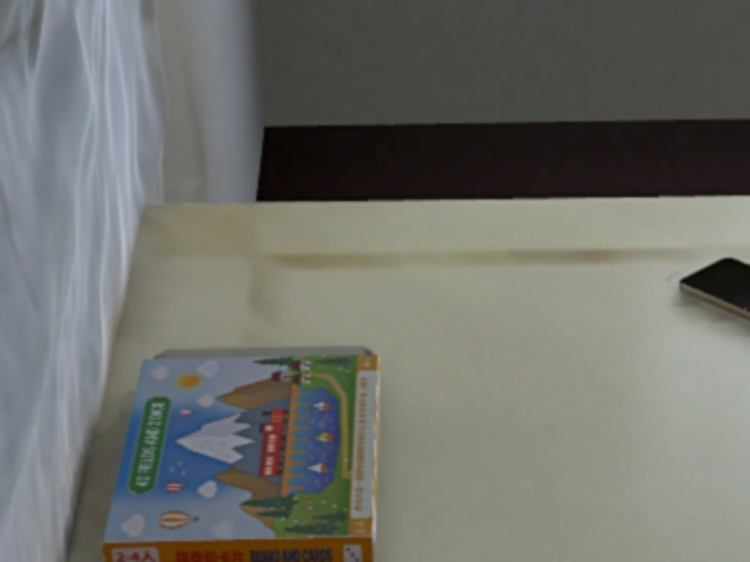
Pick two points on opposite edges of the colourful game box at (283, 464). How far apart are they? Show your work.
Actual size ≈ 20.4 cm
Edges: (120, 464), (377, 464)
Size in the image = 377 - 120 = 257 px
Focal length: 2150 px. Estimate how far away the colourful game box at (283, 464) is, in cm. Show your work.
Distance = focal length × actual size / size in the image = 2150 × 20.4 / 257 = 170.7 cm
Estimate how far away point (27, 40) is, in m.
1.555
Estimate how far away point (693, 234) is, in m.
2.167
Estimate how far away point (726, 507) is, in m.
1.738
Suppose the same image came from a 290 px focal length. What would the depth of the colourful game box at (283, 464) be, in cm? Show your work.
Distance = focal length × actual size / size in the image = 290 × 20.4 / 257 = 23.0 cm
